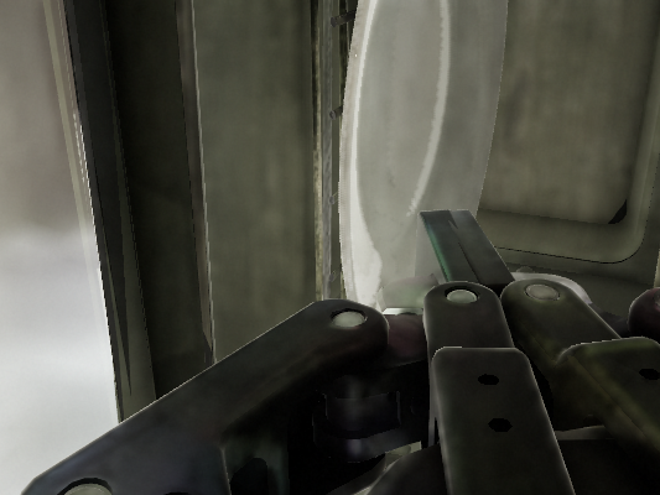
- the surface at column 593, row 196 z-depth: 41.5 cm
- the surface at column 646, row 34 to the surface at column 593, row 196 dist: 8.3 cm
- distant one of the surface at column 208, row 392, the surface at column 228, row 81: the surface at column 228, row 81
- the surface at column 270, row 253 depth from viewpoint: 30.2 cm
